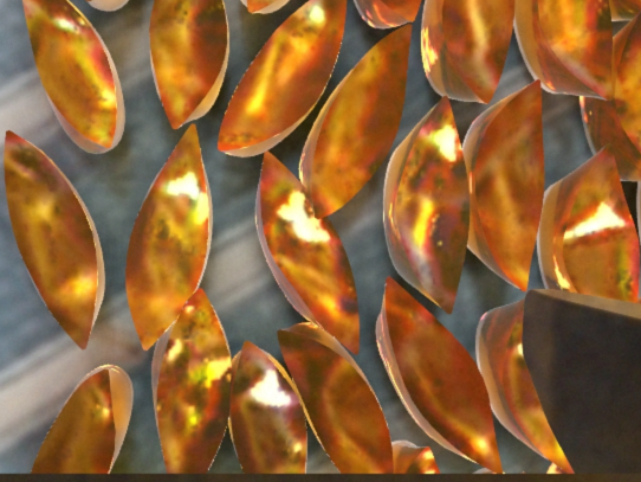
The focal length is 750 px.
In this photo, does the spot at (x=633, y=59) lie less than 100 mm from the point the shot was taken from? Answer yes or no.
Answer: no
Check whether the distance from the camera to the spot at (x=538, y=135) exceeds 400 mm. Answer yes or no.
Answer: no
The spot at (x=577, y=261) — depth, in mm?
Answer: approx. 230 mm
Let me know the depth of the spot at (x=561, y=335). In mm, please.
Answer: approx. 100 mm
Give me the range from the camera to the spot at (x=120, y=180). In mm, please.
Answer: approx. 235 mm
